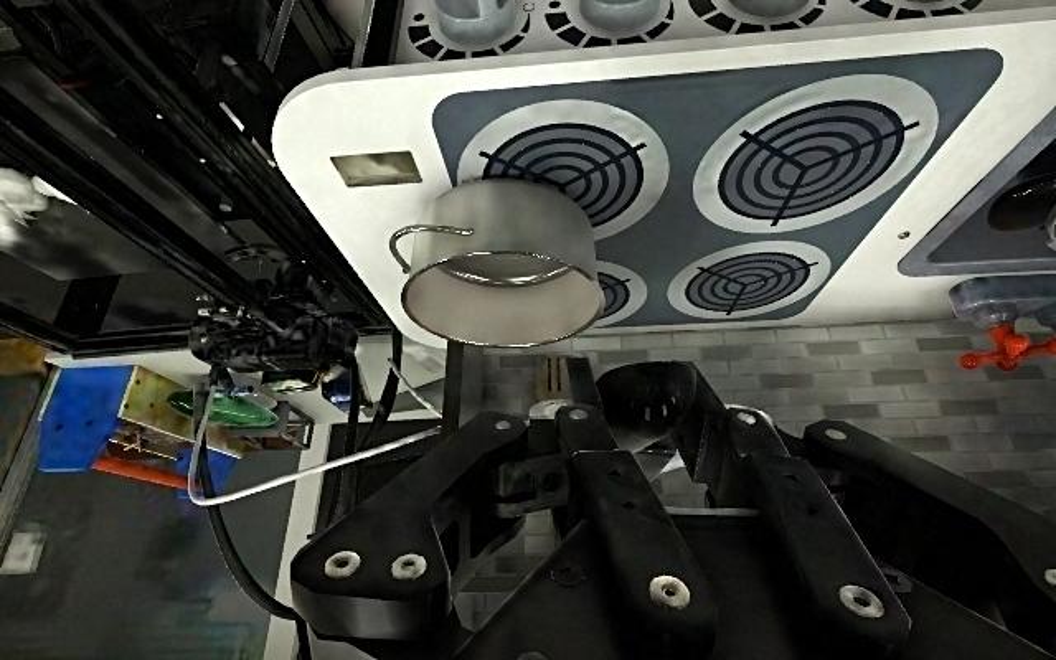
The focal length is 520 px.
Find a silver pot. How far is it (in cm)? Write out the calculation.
Pixel: (525, 235)
Opposite edges: (407, 280), (593, 248)
Size in the image = √((593 − 407)² + (280 − 248)²) = 189 px
True size ≈ 10.5 cm
Depth = focal length × true size ÷ size in the image = 520 × 10.5 ÷ 189 = 28.9 cm
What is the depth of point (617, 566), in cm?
7.4
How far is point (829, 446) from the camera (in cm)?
11.3
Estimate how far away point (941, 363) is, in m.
0.437
